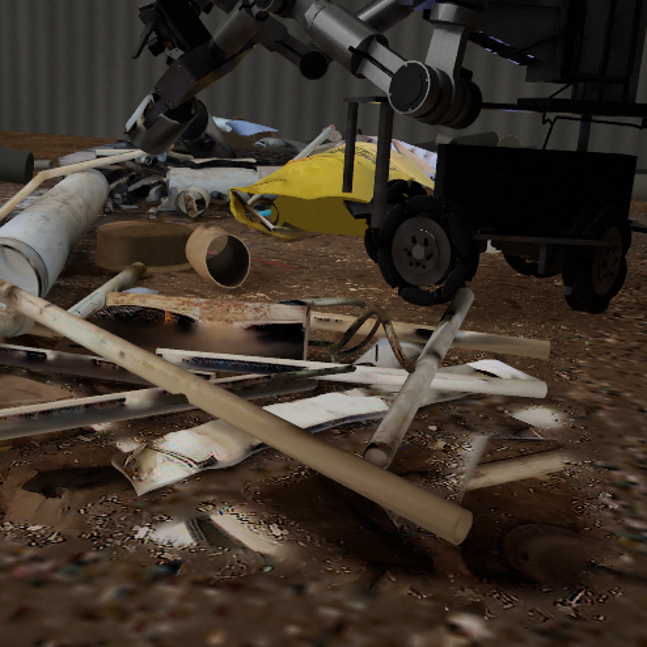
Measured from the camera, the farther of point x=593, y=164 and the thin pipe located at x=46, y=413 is point x=593, y=164.
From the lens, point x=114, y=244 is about 148.1 centimeters away.
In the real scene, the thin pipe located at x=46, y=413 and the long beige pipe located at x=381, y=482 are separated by 31.0 centimeters, point to point.
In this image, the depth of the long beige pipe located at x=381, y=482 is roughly 64.5 centimeters.
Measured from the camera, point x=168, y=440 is 75.1 centimeters away.
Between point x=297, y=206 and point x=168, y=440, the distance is 137.4 centimeters.
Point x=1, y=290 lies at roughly 98.8 centimeters from the camera.
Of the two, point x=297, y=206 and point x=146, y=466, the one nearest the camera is point x=146, y=466.
